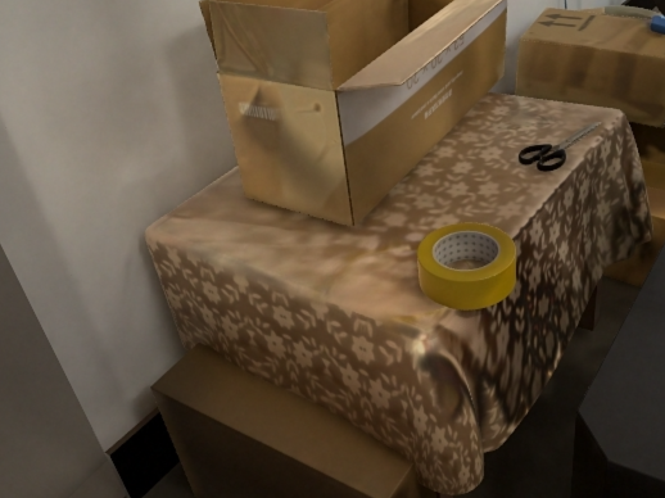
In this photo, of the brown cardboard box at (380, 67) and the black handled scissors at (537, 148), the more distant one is the black handled scissors.
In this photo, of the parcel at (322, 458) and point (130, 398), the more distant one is point (130, 398).
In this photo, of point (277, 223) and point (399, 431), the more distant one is point (277, 223).
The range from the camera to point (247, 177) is 44.6in.
